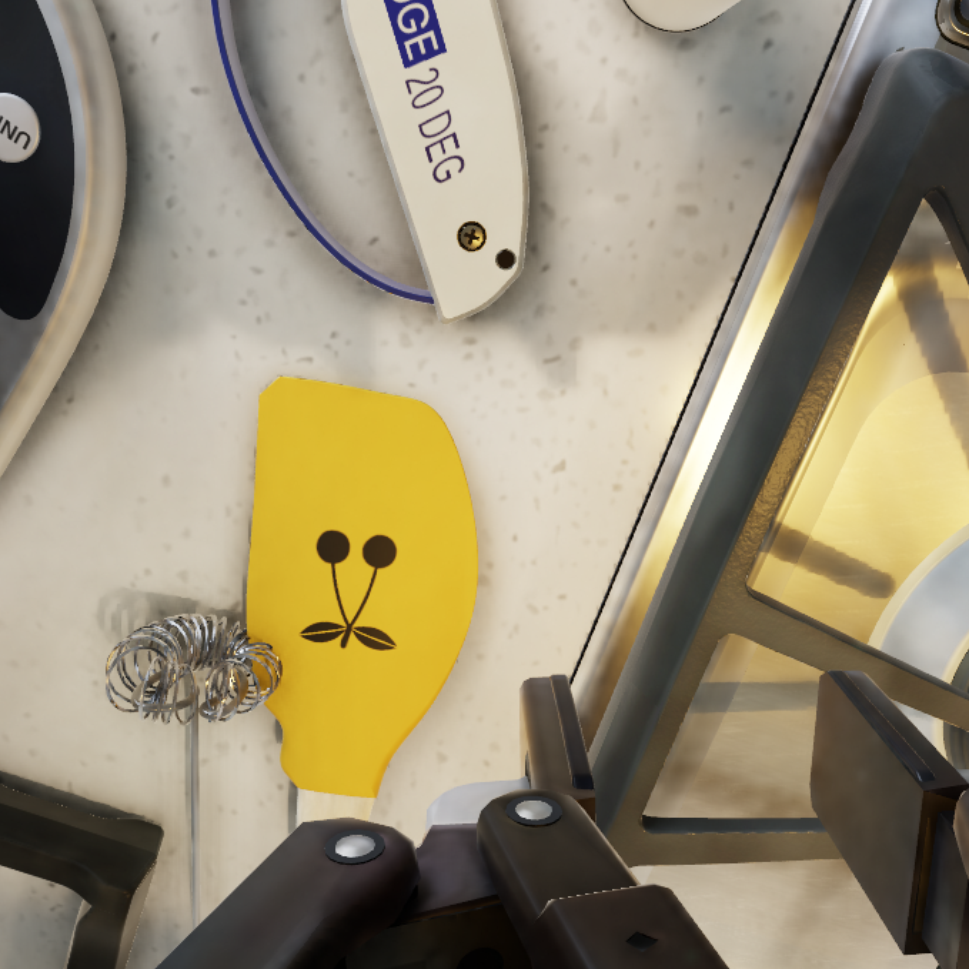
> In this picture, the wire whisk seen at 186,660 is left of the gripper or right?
Relative to the end effector, the wire whisk seen at 186,660 falls on the left.
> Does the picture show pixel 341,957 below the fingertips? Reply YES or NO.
YES.
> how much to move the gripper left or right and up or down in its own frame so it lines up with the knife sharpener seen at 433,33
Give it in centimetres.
In the gripper's frame, pointing the fingers straight at the knife sharpener seen at 433,33 calls for a shift of 3.8 cm to the left and 11.2 cm up.
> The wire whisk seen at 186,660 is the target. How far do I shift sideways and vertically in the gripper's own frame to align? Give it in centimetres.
To center the wire whisk seen at 186,660 on the tool axis, the gripper moves 10.5 cm to the left and 3.9 cm down.
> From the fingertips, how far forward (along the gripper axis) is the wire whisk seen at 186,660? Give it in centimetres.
The approach-axis offset between the TCP and the wire whisk seen at 186,660 is 13.3 cm.
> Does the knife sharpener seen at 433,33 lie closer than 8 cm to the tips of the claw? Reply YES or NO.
NO
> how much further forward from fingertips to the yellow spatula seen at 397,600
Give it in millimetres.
The forward offset of the yellow spatula seen at 397,600 from the gripper's fingertips along the tool axis is 143 mm.
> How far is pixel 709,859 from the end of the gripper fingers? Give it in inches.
The straight-line distance between the gripper tips and pixel 709,859 is 5.6 in.
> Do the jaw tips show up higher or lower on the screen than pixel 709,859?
The jaw tips are higher in the 2D image.
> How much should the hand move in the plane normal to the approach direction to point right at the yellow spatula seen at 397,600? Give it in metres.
To center the yellow spatula seen at 397,600 on the tool axis, the gripper moves 0.049 m to the left and 0.026 m down.
